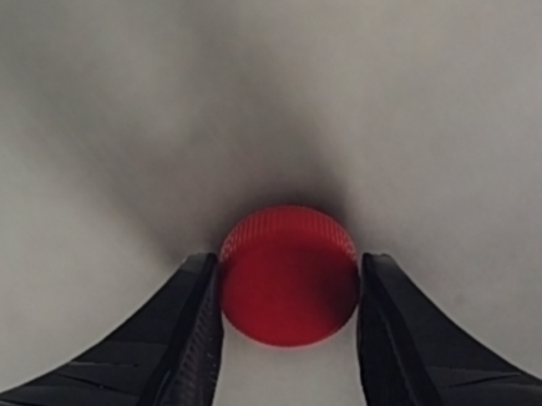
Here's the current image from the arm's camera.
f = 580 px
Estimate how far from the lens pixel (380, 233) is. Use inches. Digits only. 5.1
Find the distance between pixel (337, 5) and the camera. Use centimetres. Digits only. 10.8
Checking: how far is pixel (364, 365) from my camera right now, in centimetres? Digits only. 11.0
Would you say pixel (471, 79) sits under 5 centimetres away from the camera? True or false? False.
